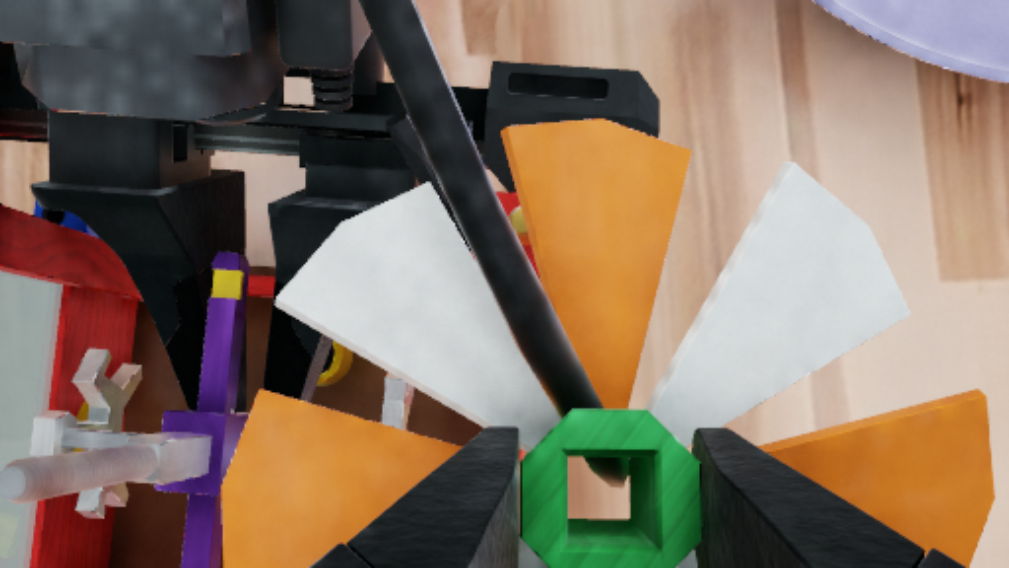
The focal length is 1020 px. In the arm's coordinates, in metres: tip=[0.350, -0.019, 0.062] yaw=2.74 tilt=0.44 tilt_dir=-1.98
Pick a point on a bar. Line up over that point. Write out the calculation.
Bar: pixel (231, 271)
Spot straight below the gripper: (599, 470)
Gap right in the picture: about -0.074 m
Gap up in the picture: about 0.035 m
Picture right, in the arm's axes = (cos(yaw), sin(yaw)) = (cos(2.74), sin(2.74)) = (-0.920, 0.391)
Picture up, in the arm's axes = (-sin(yaw), cos(yaw)) = (-0.391, -0.920)
Move = gap right * picture right + gap up * picture up = -0.074 * (-0.920, 0.391) + 0.035 * (-0.391, -0.920) = (0.054, -0.061) m
Goal = tip + move = (0.350, -0.019) + (0.054, -0.061) = (0.404, -0.080) m
Distance to move = sqrt(0.054^2 + (-0.061)^2) = 0.081 m
Already lined up (within 0.02 m)? 0.081 >= 0.02, so no
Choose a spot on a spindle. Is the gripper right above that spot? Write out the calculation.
Spindle: pixel (190, 446)
Spot straight below the gripper: (599, 470)
Gap right in the picture: about -0.072 m
Gap up in the picture: about -0.001 m
Picture right, in the arm's axes = (cos(yaw), sin(yaw)) = (cos(2.74), sin(2.74)) = (-0.920, 0.391)
Picture up, in the arm's axes = (-sin(yaw), cos(yaw)) = (-0.391, -0.920)
Move = gap right * picture right + gap up * picture up = -0.072 * (-0.920, 0.391) + (-0.001) * (-0.391, -0.920) = (0.067, -0.027) m
Goal = tip + move = (0.350, -0.019) + (0.067, -0.027) = (0.417, -0.046) m
Distance to move = sqrt(0.067^2 + (-0.027)^2) = 0.072 m
Lined up (within 0.02 m)? 0.072 >= 0.02, so no
